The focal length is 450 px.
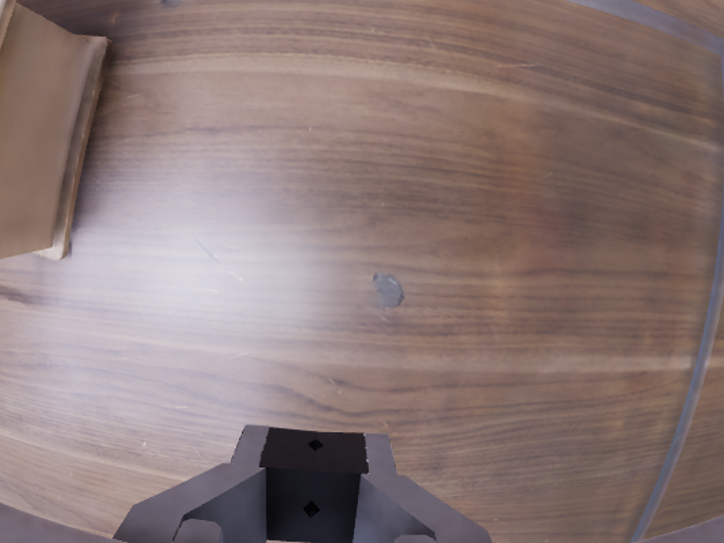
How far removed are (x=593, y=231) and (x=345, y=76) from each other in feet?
0.62

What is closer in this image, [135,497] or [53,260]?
[53,260]

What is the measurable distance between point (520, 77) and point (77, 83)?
10.85 inches

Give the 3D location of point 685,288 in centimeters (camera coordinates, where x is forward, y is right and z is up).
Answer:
(28.3, 24.9, -1.4)

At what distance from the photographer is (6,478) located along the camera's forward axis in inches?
11.07

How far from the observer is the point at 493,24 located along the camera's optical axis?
245 millimetres

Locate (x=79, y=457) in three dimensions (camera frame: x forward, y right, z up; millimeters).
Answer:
(279, -218, -147)

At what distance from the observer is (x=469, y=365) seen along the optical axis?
28.1 cm

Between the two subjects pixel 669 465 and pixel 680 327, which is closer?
pixel 680 327

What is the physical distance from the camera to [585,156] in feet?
0.86

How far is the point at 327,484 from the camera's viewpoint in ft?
0.23

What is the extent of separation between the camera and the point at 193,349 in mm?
269

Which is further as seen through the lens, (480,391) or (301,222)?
(480,391)

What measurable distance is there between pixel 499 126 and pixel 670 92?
15.0 cm

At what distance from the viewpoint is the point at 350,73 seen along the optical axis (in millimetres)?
246

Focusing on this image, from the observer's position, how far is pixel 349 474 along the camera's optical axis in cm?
7.1

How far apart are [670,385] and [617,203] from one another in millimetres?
160
